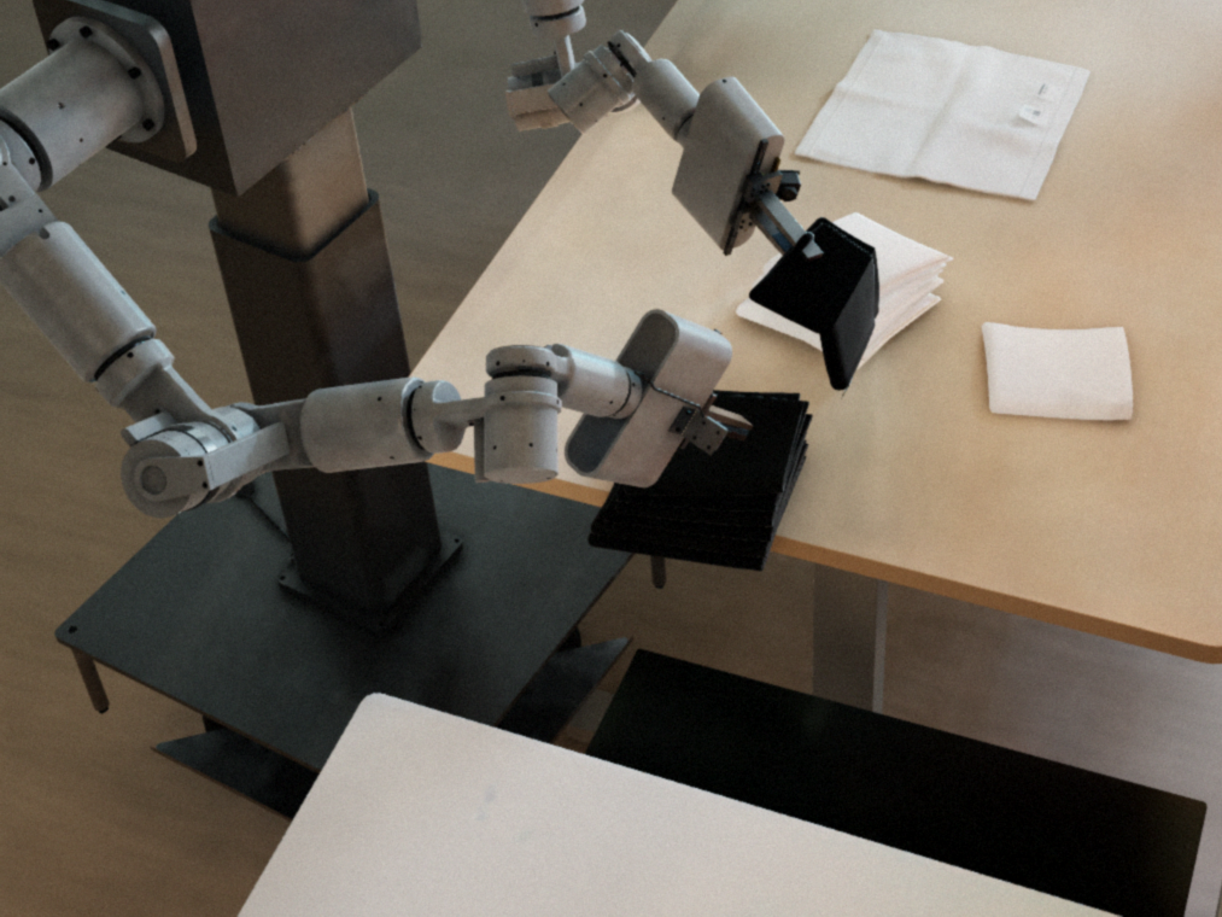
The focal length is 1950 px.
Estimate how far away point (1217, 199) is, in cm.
234.6
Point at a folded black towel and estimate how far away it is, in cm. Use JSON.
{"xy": [825, 291], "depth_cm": 188.8}
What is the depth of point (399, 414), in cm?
159.5
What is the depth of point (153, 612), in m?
2.468
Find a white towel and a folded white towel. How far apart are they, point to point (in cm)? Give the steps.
White towel: pixel (947, 105), depth ≈ 248.4 cm
Folded white towel: pixel (1054, 366), depth ≈ 210.6 cm
Gap across the image ≈ 33.7 cm
Depth gap = 248.4 - 210.6 = 37.8 cm
Total distance = sqrt(gap across the image^2 + depth gap^2) = sqrt(33.7^2 + 37.8^2) = 50.6 cm
